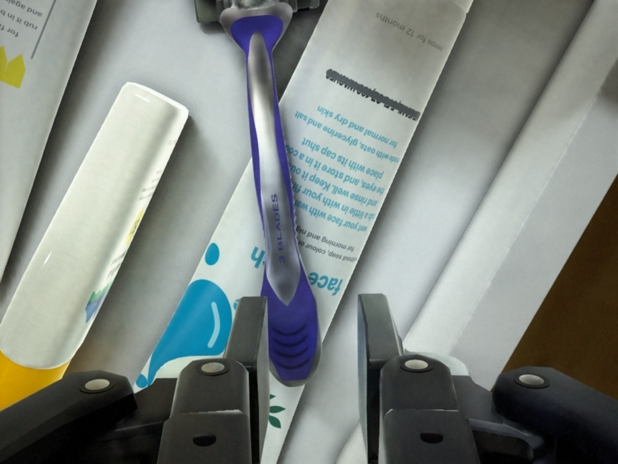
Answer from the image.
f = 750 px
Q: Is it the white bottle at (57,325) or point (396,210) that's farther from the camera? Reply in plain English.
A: point (396,210)
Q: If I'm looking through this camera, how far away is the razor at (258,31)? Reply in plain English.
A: 21.8 cm or so.
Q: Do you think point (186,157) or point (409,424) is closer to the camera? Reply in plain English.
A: That would be point (409,424).
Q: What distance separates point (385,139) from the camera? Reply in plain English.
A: Around 21.6 cm.
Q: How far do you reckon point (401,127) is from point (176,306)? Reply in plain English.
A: About 9.9 cm apart.
